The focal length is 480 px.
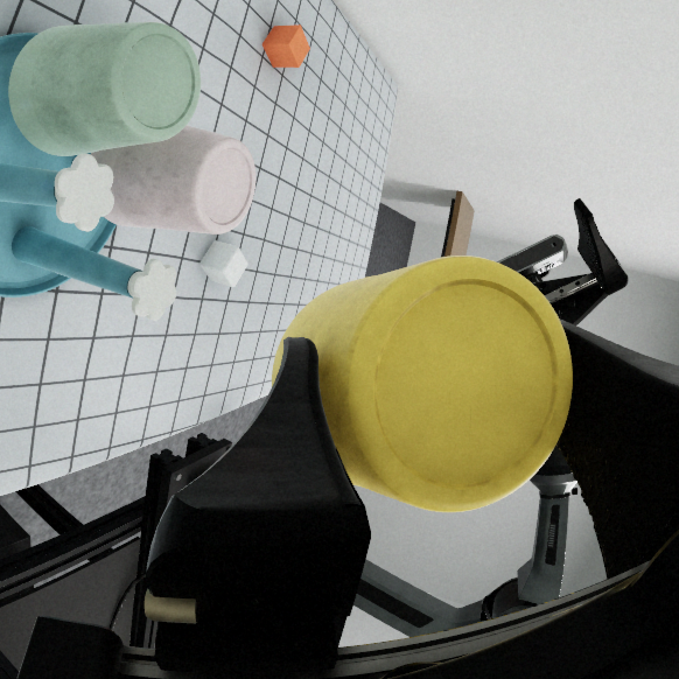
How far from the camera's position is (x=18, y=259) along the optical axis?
265 millimetres

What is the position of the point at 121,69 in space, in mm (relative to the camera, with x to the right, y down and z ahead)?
(-85, -107, 154)

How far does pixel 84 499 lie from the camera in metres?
1.436

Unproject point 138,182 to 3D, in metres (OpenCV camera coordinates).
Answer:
(-0.109, -0.085, 0.233)

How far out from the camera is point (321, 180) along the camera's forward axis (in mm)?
656

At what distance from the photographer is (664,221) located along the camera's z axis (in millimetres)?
1467

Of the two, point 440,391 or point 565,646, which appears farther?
point 440,391

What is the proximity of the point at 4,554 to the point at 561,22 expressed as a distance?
3.605ft

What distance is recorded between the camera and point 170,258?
0.418 metres

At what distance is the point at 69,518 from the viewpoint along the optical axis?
66.0cm

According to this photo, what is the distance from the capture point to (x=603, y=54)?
52.1cm

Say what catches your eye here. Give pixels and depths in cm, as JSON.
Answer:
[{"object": "orange block", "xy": [287, 41], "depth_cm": 42.5}, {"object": "green cup", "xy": [90, 88], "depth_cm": 15.6}, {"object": "white block", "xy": [223, 265], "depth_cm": 45.1}]

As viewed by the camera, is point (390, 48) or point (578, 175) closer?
point (390, 48)

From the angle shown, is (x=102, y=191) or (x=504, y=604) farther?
(x=504, y=604)

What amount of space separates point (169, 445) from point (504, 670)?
194.2 centimetres

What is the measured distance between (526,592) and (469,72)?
764 mm

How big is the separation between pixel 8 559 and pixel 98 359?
0.277m

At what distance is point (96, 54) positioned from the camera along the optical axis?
15.1cm
